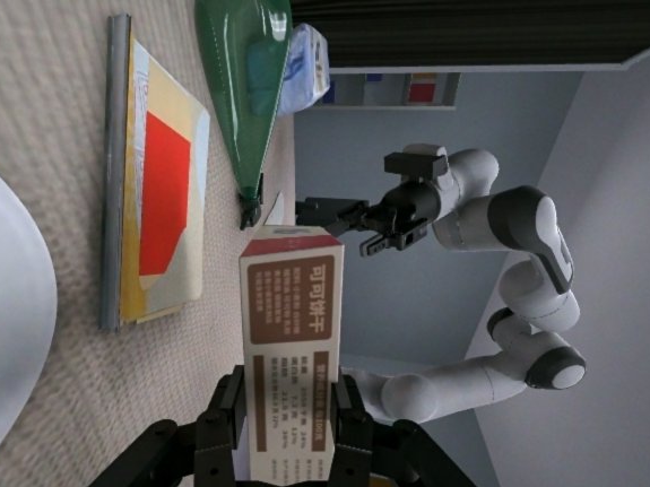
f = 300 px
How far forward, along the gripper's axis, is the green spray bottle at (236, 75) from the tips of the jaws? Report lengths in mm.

approx. 196 mm

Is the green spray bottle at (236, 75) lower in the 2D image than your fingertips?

no

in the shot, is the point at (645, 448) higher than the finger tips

no

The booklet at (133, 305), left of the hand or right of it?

left

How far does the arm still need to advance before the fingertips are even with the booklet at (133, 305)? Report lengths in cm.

approx. 7.9 cm

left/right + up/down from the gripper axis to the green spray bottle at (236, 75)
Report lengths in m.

left: 0.053 m; up: 0.212 m

